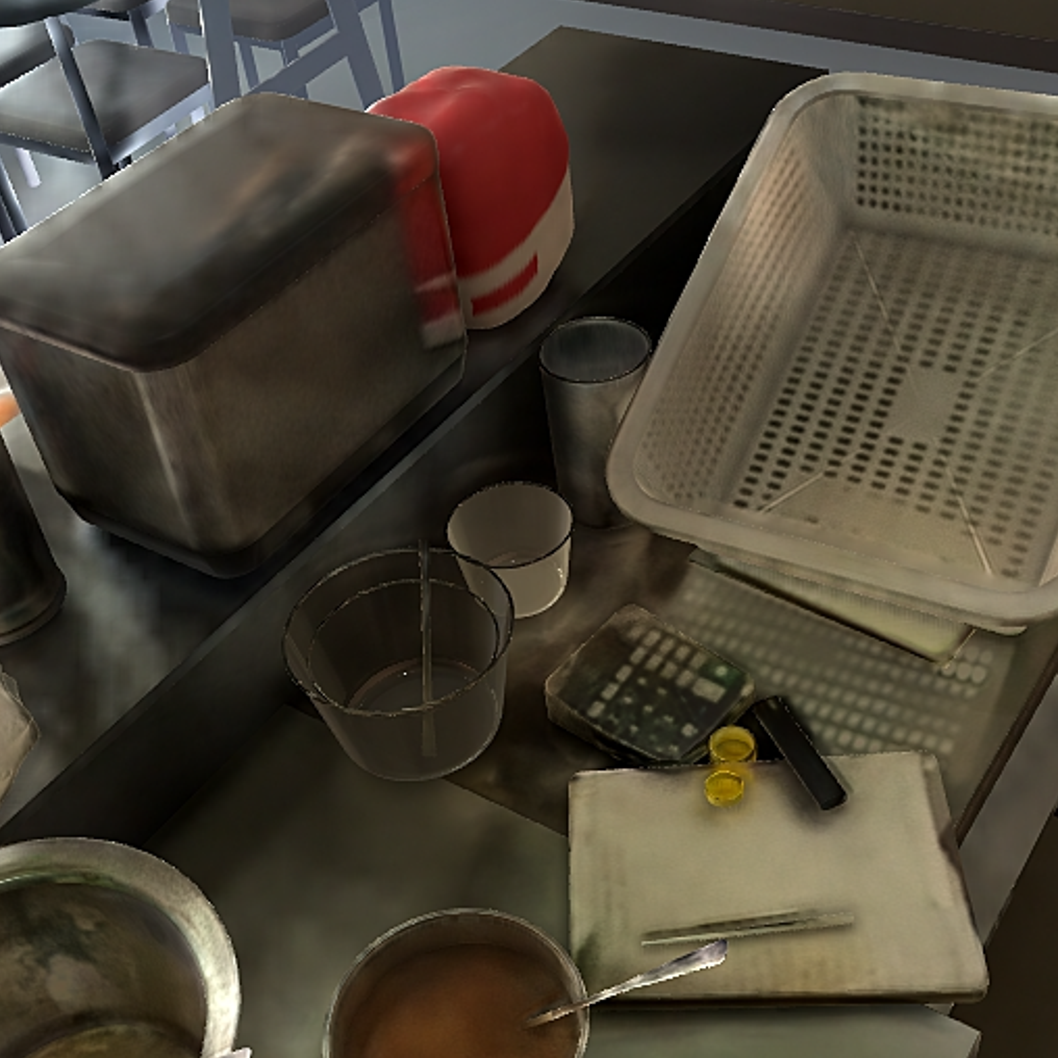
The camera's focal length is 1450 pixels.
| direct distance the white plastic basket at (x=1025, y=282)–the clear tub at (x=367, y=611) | 26 inches |
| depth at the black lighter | 42 inches |
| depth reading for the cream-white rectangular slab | 39 inches |
